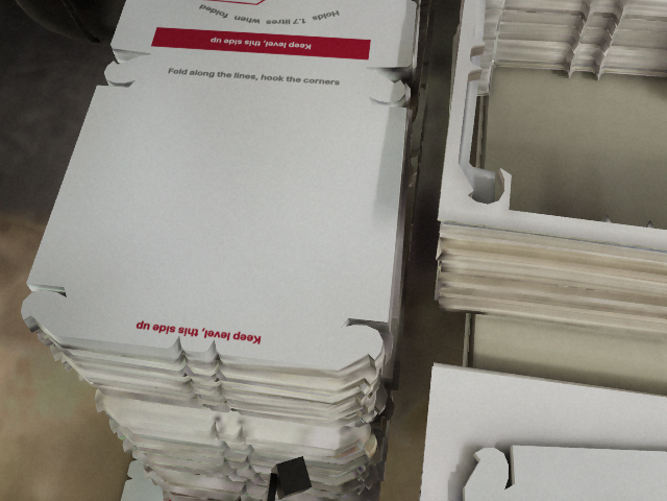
Can you tell how far the flattened cardboard boxes at (349, 457) is from the camera? (Unit: meters) Reply in plain English.
The depth is 0.815 metres.
Can you tell how far pixel (316, 20) is from the camera? (Unit: meters) Reply in plain English.
The depth is 0.790 metres.
Can you tell how far pixel (170, 33) is from the camera? (Unit: meters) Reply in plain English.
The depth is 0.791 metres.
Can you tell how far pixel (427, 443) is from the camera? (Unit: meters) Reply in plain English.
The depth is 0.698 metres.
Can you tell how far pixel (465, 356) is from the camera? (Unit: meters) Reply in plain English.
The depth is 0.779 metres.
Can you tell how far pixel (263, 303) is from the camera? (Unit: meters) Reply in plain English.
The depth is 0.639 metres.
